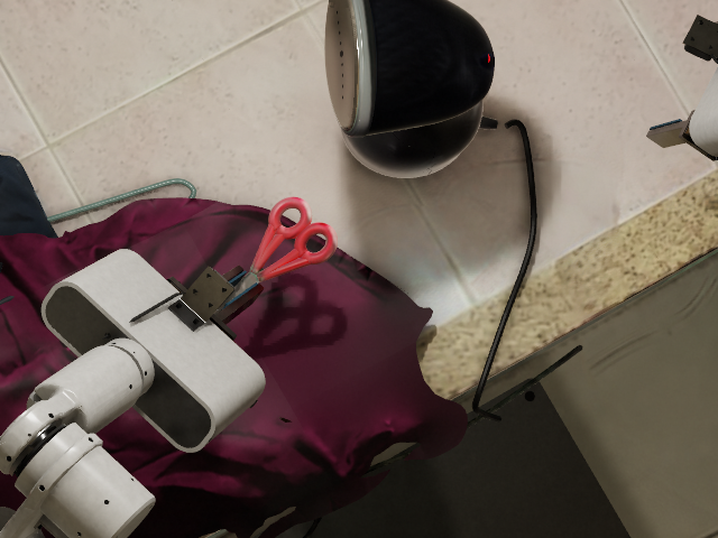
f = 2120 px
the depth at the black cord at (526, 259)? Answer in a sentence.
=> In this image, the depth of the black cord at (526, 259) is roughly 1.9 m.
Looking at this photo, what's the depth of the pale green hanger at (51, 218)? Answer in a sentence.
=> The depth at the pale green hanger at (51, 218) is 1.9 m.
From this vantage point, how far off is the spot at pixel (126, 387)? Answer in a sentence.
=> The z-distance from the camera to the spot at pixel (126, 387) is 1.5 m.
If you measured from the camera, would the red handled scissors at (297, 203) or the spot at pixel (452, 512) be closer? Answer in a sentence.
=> Checking the red handled scissors at (297, 203) against the spot at pixel (452, 512), the one with less depth is the red handled scissors at (297, 203).
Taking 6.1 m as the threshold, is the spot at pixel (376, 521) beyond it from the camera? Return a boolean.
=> false
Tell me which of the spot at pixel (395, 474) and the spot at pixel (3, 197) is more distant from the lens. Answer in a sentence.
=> Of the spot at pixel (395, 474) and the spot at pixel (3, 197), the more remote from the camera is the spot at pixel (395, 474).
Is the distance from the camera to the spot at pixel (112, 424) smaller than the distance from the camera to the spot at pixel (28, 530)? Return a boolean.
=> false
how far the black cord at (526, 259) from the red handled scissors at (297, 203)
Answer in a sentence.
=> The actual distance between the black cord at (526, 259) and the red handled scissors at (297, 203) is close to 0.3 m.
